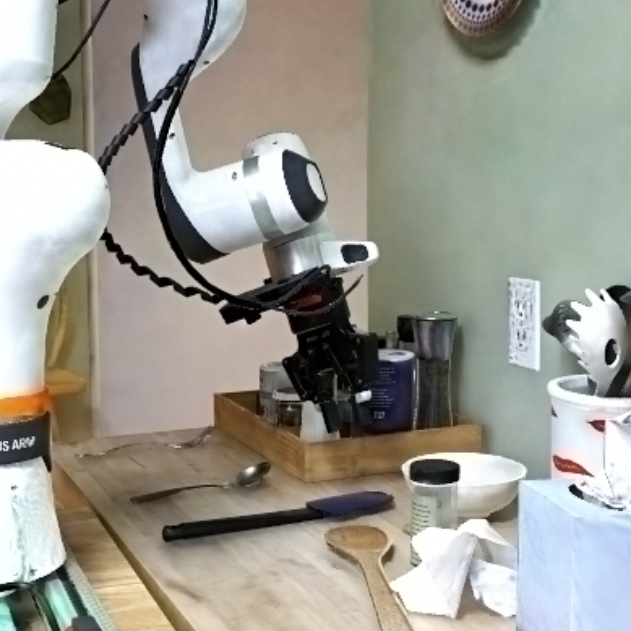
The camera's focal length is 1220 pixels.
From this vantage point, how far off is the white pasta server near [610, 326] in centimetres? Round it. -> ~115 cm
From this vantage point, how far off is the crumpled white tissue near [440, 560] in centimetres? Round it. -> ~107 cm
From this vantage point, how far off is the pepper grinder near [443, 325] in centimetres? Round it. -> ~165 cm
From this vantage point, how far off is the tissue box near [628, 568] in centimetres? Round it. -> ~98 cm
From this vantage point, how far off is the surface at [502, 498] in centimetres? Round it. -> ~138 cm
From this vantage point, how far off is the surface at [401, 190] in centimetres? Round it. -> ~185 cm
